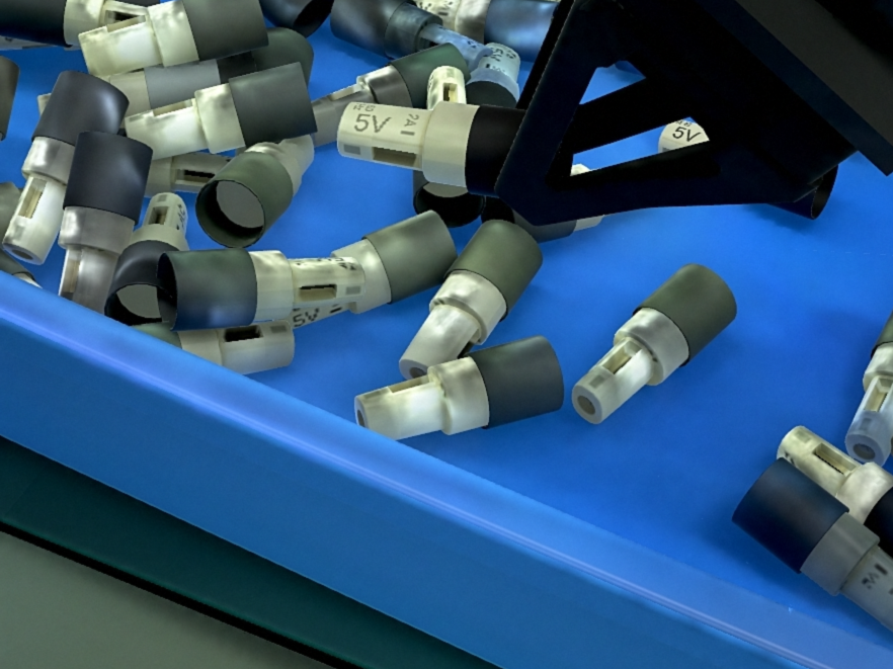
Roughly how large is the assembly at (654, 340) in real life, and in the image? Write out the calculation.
True size: about 5.9 cm
Endpoints: (577, 412), (722, 279)
Size in pixels = sqrt((722 - 577)^2 + (412 - 279)^2) = 197 px
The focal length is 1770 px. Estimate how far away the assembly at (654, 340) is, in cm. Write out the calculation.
Depth = focal length * true size / size in pixels = 1770 * 5.9 / 197 = 53.0 cm
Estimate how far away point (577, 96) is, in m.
0.39
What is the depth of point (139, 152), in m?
0.51
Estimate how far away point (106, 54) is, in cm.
54.4
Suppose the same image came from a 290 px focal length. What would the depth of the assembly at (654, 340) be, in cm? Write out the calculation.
Depth = focal length * true size / size in pixels = 290 * 5.9 / 197 = 8.7 cm
